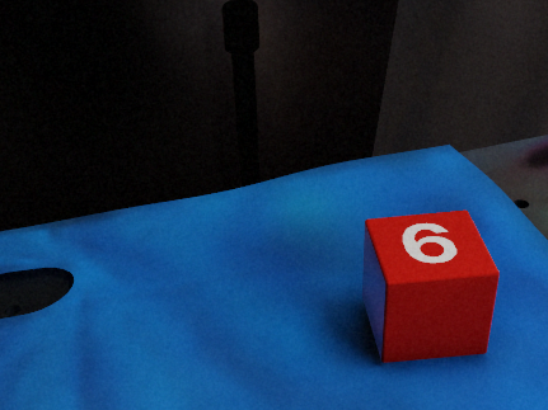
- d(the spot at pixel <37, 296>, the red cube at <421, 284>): 5.0 inches.
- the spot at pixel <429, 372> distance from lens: 9.4 inches.
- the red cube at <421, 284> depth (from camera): 8.9 inches.
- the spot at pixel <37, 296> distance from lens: 10.8 inches.
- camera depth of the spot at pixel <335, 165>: 13.0 inches.
